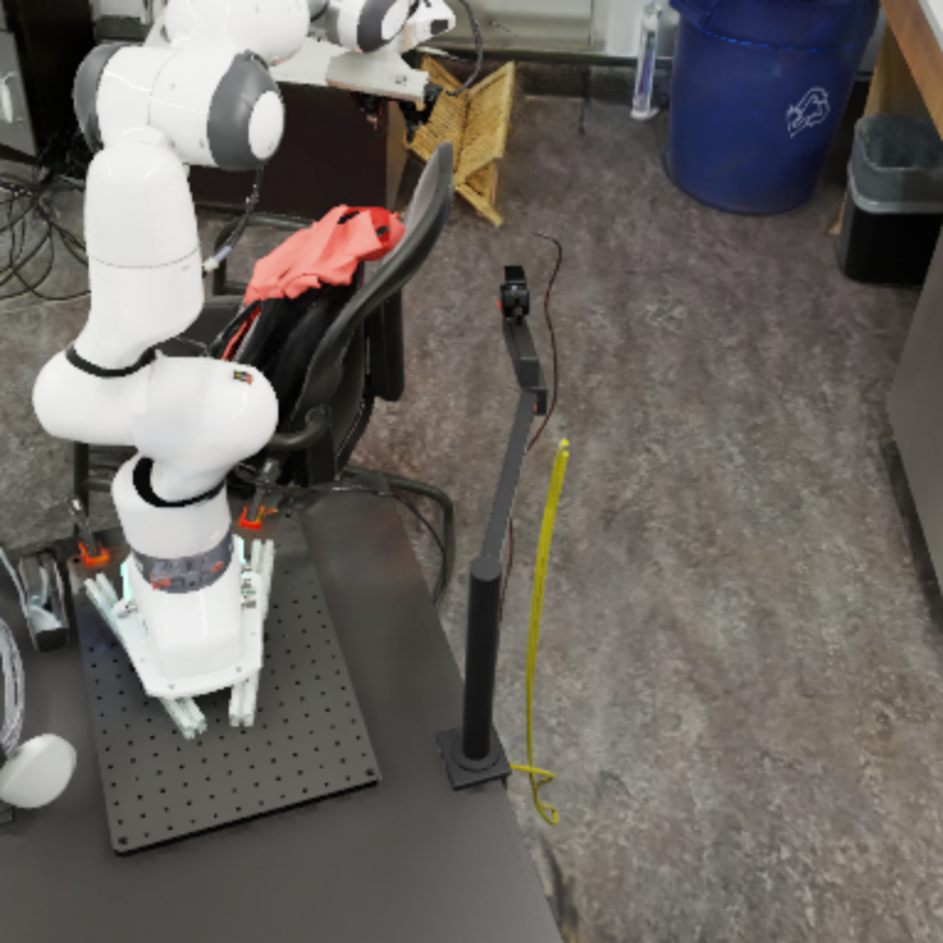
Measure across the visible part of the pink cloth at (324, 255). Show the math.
Physical size ≈ 26.6 cm
Edge pixels: (246, 304), (391, 214)
Size in pixels = √((391 − 246)² + (304 − 214)²) = 171 px
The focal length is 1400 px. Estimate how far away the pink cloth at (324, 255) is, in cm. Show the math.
Depth = focal length × physical size / size in pixels = 1400 × 26.6 / 171 = 217.8 cm
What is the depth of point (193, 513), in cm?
159.4
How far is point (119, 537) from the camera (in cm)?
189.6
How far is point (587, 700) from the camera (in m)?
2.670
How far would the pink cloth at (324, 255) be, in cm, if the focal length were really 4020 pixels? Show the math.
Depth = focal length × physical size / size in pixels = 4020 × 26.6 / 171 = 625.3 cm
